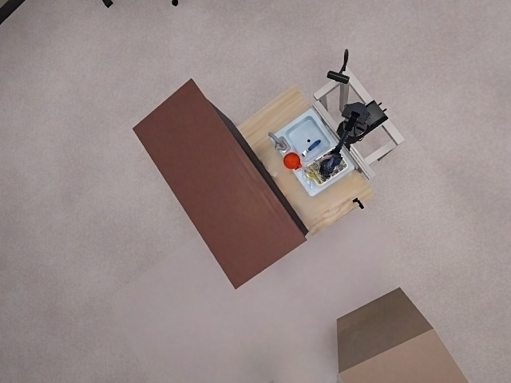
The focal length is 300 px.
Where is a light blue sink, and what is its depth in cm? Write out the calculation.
Pixel: (310, 131)
Endpoints: (281, 153), (324, 124)
Span in the image = sqrt((324 - 281)^2 + (153 - 124)^2) = 52 px
Real span: about 27.0 cm
Distance = focal length * real span / span in the image = 300 * 27.0 / 52 = 155.8 cm
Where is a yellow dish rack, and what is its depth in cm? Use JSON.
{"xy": [314, 174], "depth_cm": 162.0}
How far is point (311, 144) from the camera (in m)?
1.64
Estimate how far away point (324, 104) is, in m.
1.85
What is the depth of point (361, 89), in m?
1.60
